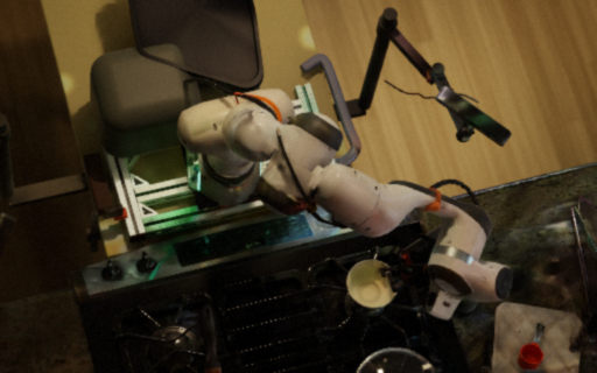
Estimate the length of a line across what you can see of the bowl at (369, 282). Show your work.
Physical size ≈ 11.2 cm
Edges: (364, 260), (375, 309)
Size in pixels = √((375 - 364)² + (309 - 260)²) = 50 px
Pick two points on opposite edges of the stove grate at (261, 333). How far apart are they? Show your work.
Physical size ≈ 21.3 cm
Edges: (227, 344), (319, 317)
Size in pixels = √((319 - 227)² + (344 - 317)²) = 96 px
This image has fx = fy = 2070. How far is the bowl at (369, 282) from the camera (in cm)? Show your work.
Distance from the camera = focal length · physical size / size in pixels = 2070 · 11.2 / 50 = 463.7 cm
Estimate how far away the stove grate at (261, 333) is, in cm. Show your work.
Distance from the camera = focal length · physical size / size in pixels = 2070 · 21.3 / 96 = 459.3 cm
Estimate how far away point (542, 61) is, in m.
5.90
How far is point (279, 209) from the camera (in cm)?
412.4
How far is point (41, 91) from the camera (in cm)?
573.0
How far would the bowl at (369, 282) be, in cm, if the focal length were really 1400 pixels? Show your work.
Distance from the camera = focal length · physical size / size in pixels = 1400 · 11.2 / 50 = 313.6 cm
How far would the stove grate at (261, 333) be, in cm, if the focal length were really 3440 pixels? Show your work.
Distance from the camera = focal length · physical size / size in pixels = 3440 · 21.3 / 96 = 763.2 cm
